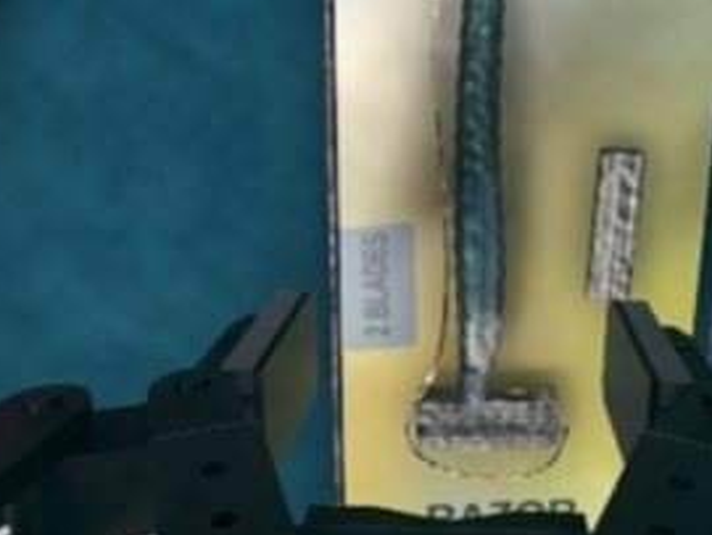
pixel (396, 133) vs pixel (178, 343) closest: pixel (396, 133)
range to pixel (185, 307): 21.9 centimeters
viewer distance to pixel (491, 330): 18.1 centimeters
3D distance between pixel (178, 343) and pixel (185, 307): 1.1 centimeters
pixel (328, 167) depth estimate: 19.6 centimeters
